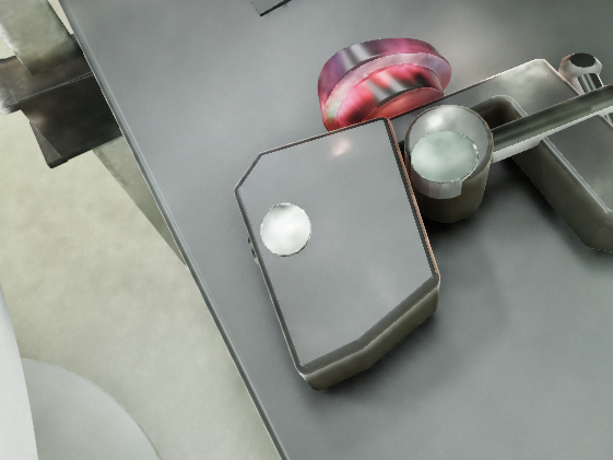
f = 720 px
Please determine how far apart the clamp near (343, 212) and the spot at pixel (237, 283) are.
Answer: approx. 3.5 centimetres
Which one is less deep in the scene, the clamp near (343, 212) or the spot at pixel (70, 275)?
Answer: the clamp near (343, 212)
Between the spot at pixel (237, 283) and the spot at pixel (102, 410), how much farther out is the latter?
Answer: approx. 80.1 centimetres
